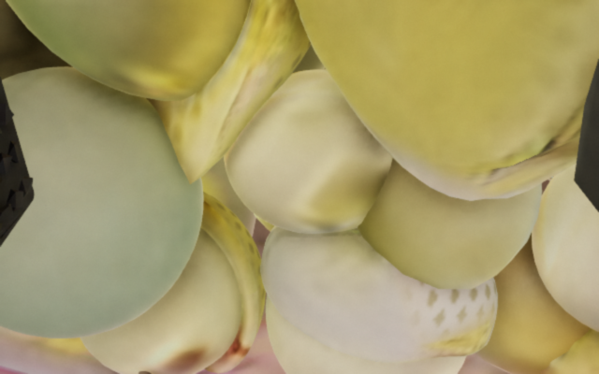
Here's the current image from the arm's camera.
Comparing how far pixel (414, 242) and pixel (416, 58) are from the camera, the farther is pixel (414, 242).
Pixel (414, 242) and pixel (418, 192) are 18 mm apart.
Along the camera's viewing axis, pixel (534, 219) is 222 mm out.
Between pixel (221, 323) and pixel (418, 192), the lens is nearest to pixel (418, 192).
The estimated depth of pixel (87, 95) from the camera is 208 mm.
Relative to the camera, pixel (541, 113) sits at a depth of 141 mm.
